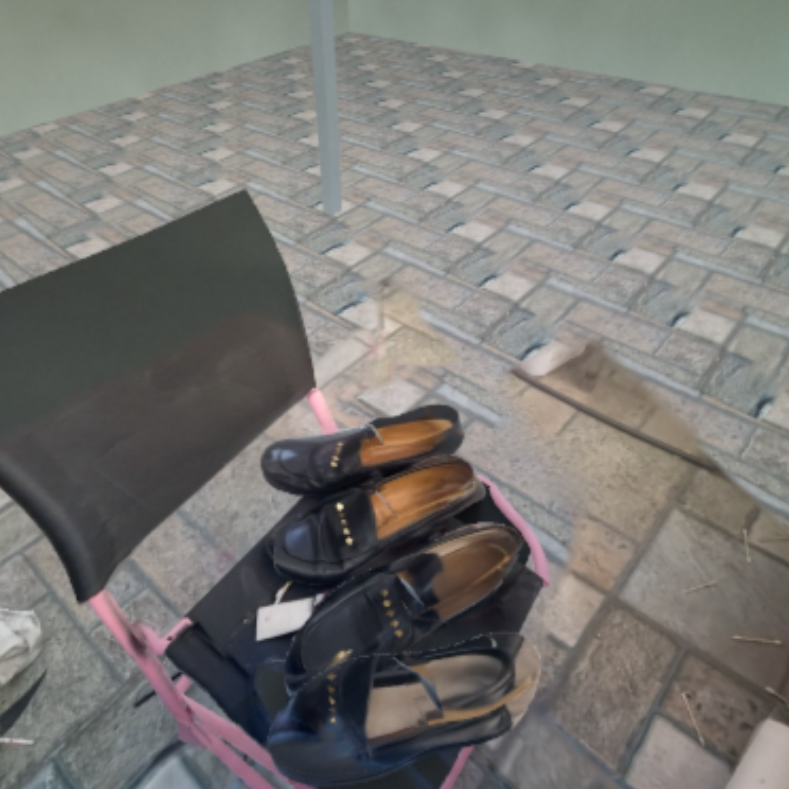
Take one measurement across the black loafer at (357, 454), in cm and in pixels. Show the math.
Actual span ≈ 28.9 cm
Edges: (265, 477), (461, 430)
Span in the image = √((461 - 265)² + (477 - 430)²) = 202 px
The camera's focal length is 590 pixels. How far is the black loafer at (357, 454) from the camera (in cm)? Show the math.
Distance from the camera = focal length × actual span / span in the image = 590 × 28.9 / 202 = 84.4 cm
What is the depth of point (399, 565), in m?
0.692
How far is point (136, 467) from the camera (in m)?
0.674
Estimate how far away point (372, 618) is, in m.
0.629
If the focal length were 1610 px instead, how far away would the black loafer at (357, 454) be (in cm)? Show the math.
Distance from the camera = focal length × actual span / span in the image = 1610 × 28.9 / 202 = 230.3 cm
